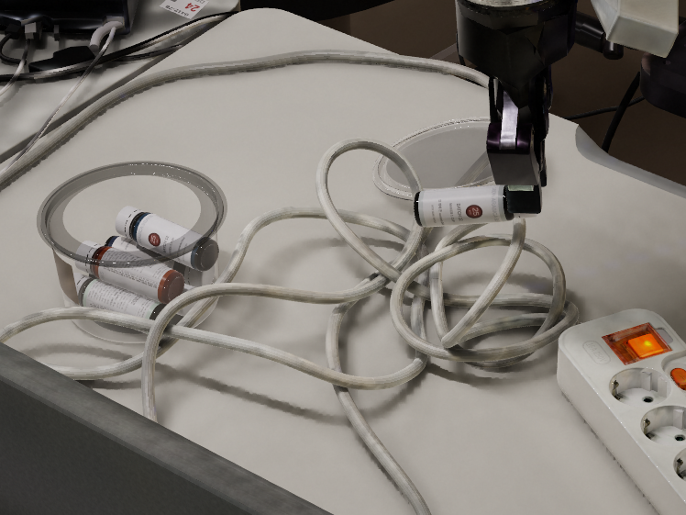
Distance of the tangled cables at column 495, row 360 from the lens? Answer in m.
1.70 m.

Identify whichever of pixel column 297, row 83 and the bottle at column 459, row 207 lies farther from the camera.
Pixel column 297, row 83.

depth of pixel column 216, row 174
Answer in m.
1.93 m.

